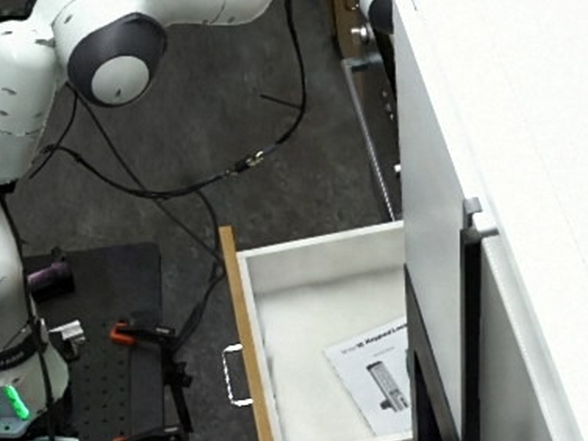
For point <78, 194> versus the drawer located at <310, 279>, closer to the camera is the drawer located at <310, 279>.
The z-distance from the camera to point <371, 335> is 8 feet.
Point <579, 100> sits 4 feet from the camera.
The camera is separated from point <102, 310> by 8 feet.
